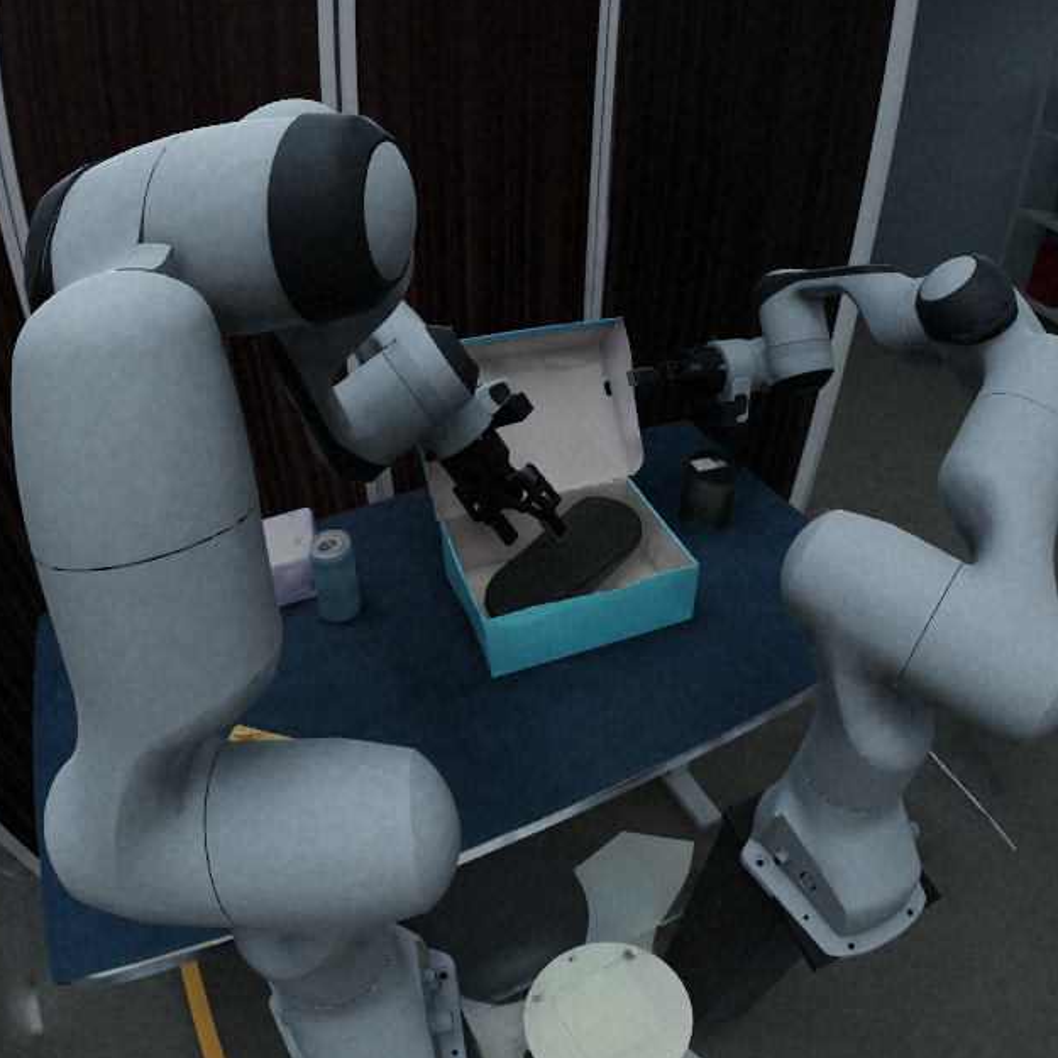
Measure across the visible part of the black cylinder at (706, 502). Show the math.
Physical span ≈ 12.8 cm
Edge pixels: (701, 531), (717, 450)
Apparent span = √((717 − 701)² + (531 − 450)²) = 83 px
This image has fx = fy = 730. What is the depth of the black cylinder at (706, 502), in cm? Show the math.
Distance = focal length × physical span ÷ apparent span = 730 × 12.8 ÷ 83 = 112.6 cm
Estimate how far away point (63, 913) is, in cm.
58.2
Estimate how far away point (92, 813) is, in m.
0.29
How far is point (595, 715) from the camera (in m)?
0.86
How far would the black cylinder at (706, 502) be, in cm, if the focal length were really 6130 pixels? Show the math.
Distance = focal length × physical span ÷ apparent span = 6130 × 12.8 ÷ 83 = 945.3 cm
